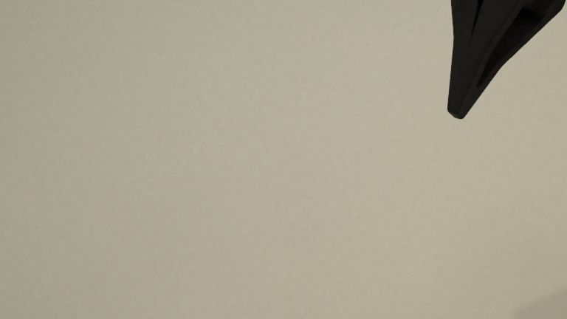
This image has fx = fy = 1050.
(1) In three-dimensional space, how far apart are the point at <471, 57> and the point at <518, 21>? A rough figure will do. Tell me briefly.
Solution: 4 cm or so.
(2) How far does the point at <471, 41> lie from the point of view of this shot? A rough figure will do. Answer in a sentence.
Solution: The point at <471, 41> sits about 46 cm away.
(3) How far is it from the point at <521, 4> over to the point at <458, 75>? A rough figure will do. Tell me briefly.
Solution: Around 4 cm, point to point.
(4) Estimate the distance that separates the point at <470, 17> and the point at <471, 41>. A rough figure will do. Tell me briefly.
Solution: Approximately 1 cm.
(5) Please report the distance between the lens and the point at <531, 18>. A rough figure will do. Answer in a sentence.
Solution: I'd estimate 49 cm.
(6) So how far away from us is the point at <521, 4> in this picture? A rough figure will do. Tell me briefly.
Solution: 45 cm.
